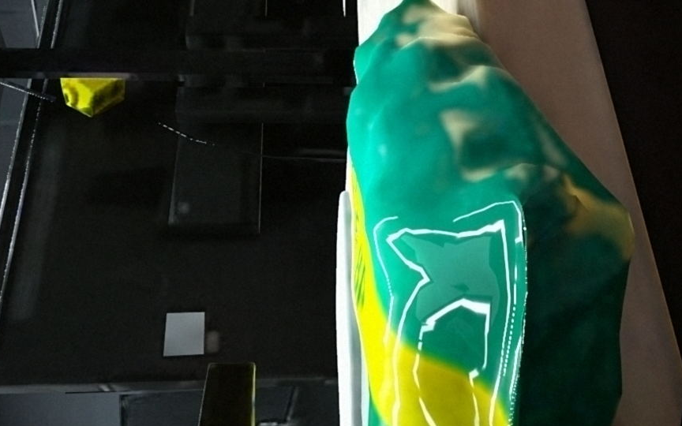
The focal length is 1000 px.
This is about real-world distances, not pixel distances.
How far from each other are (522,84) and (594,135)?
27 millimetres

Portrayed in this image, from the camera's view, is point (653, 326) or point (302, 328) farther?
point (302, 328)

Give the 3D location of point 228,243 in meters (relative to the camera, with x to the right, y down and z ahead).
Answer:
(-0.232, 0.063, 2.060)

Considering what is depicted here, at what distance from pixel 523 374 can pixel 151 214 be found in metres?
2.004

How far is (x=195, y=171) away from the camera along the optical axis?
213.3 centimetres

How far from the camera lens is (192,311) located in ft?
6.435

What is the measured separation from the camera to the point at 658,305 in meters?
0.240

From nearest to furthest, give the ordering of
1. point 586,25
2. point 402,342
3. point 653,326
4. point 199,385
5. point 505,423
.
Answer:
1. point 505,423
2. point 402,342
3. point 653,326
4. point 586,25
5. point 199,385

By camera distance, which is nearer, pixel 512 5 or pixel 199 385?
pixel 512 5

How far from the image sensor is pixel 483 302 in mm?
141

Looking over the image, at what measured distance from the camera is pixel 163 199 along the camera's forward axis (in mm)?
2124

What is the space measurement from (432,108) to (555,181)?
0.234 feet

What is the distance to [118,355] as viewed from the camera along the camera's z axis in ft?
6.234

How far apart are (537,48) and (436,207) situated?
158 mm

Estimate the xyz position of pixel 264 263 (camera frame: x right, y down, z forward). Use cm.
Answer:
(-15.7, 10.2, 203.3)

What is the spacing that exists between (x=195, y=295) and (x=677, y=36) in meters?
1.712

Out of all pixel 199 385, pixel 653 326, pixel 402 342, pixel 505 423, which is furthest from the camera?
pixel 199 385

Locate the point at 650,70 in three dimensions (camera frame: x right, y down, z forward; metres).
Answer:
(0.100, -0.046, 0.324)

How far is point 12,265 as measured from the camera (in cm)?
201.7

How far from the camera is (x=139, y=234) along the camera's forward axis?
2.069m

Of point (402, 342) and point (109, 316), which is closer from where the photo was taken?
point (402, 342)

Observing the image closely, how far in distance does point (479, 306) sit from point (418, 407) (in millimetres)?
24

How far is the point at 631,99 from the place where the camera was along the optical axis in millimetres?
315
